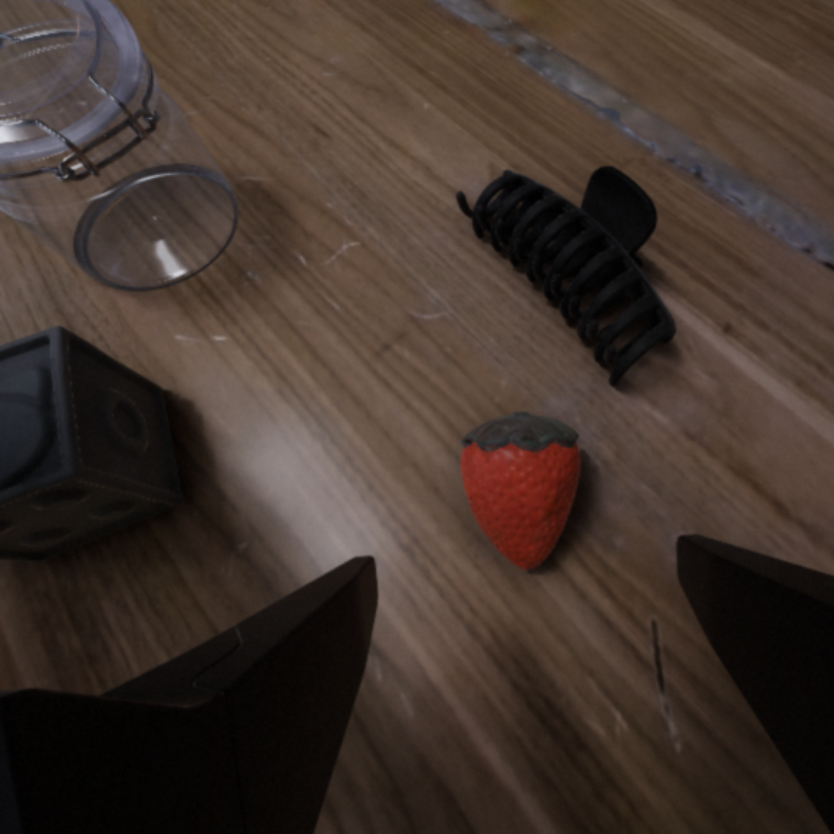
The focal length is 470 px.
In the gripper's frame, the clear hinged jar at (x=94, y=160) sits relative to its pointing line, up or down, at 0.111 m up.
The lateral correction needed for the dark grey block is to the left.
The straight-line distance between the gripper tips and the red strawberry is 0.049 m.
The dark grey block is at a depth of 0.136 m.
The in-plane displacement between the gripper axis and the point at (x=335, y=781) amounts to 0.056 m left and 0.091 m down.
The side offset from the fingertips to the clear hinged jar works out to 0.145 m left.
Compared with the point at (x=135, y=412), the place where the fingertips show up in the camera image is lower.
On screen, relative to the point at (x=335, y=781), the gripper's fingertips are higher.
